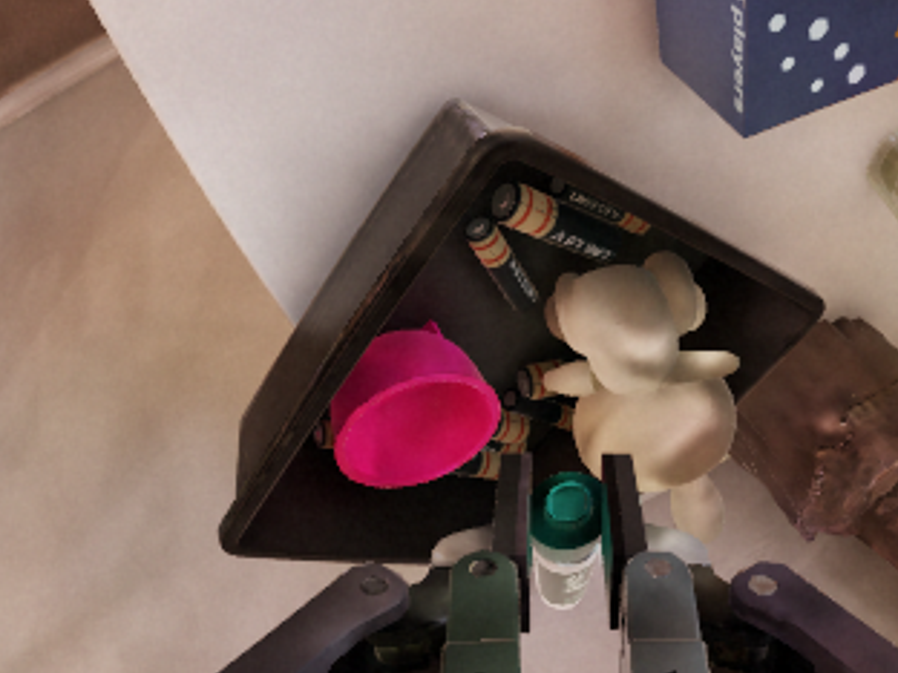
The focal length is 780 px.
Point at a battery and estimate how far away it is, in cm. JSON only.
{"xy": [484, 231], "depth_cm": 24.2}
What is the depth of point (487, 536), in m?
0.151
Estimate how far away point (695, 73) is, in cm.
21.3
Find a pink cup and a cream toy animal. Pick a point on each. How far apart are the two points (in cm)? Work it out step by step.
Pink cup: at (404, 438), depth ≈ 28.5 cm
Cream toy animal: at (628, 363), depth ≈ 25.2 cm
Difference across the image ≈ 8.5 cm
Depth difference = 28.5 − 25.2 = 3.3 cm
Distance = √(difference across the image² + depth difference²) = √(8.5² + 3.3²) = 9.1 cm
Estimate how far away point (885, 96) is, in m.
0.290
